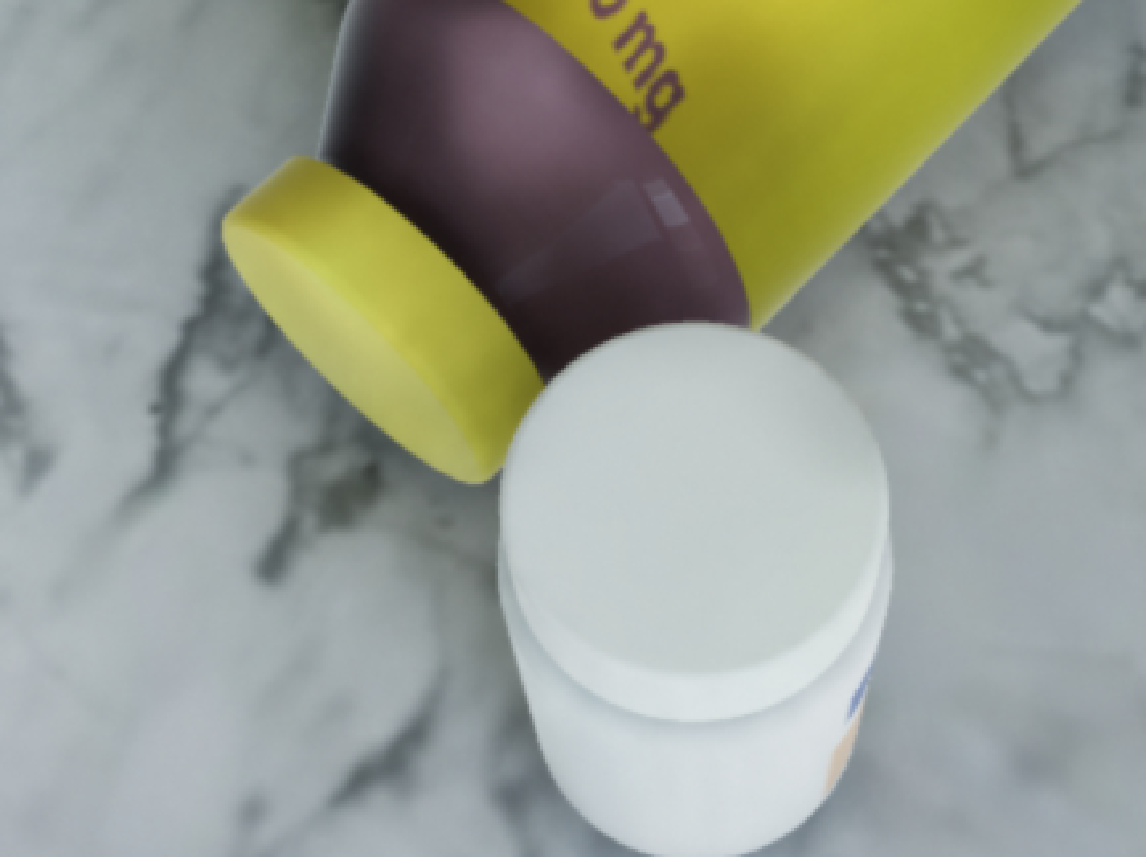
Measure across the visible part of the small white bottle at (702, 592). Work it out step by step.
Physical size ≈ 4.9 cm
Endpoints: (500, 592), (888, 592)
Size in pixels = 888 - 500 = 388 px
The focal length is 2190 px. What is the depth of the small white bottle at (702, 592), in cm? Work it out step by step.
Distance = focal length * physical size / size in pixels = 2190 * 4.9 / 388 = 27.7 cm
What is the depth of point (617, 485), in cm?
26.5
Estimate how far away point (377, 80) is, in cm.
31.7
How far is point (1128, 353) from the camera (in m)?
0.379
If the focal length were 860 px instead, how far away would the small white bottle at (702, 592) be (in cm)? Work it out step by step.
Distance = focal length * physical size / size in pixels = 860 * 4.9 / 388 = 10.9 cm
